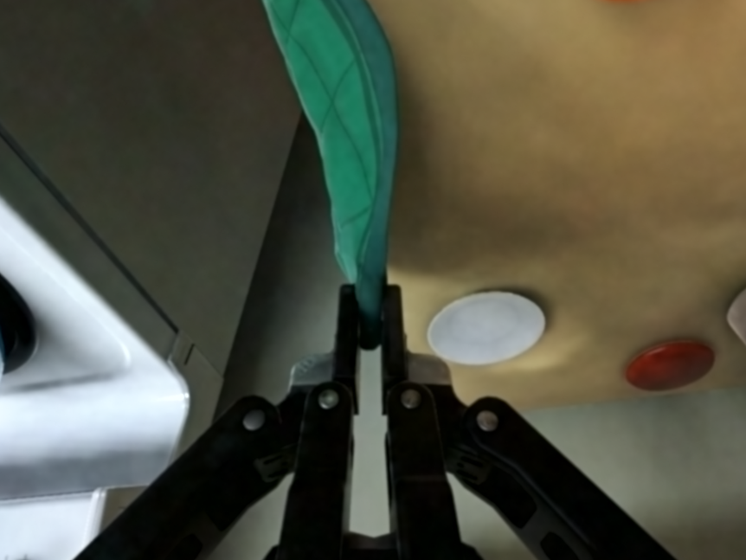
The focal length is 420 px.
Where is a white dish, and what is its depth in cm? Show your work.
Location: (517, 321)
Opposite edges: (428, 339), (543, 316)
Size in the image = sqrt((543 - 428)^2 + (339 - 316)^2) = 117 px
Actual size ≈ 9.3 cm
Distance = focal length * actual size / size in the image = 420 * 9.3 / 117 = 33.4 cm
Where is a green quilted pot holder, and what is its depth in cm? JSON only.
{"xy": [356, 163], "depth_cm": 14.5}
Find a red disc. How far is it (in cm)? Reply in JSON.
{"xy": [652, 363], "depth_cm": 38.0}
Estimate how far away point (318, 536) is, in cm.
7.9
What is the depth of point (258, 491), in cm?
11.1
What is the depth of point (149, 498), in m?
0.09
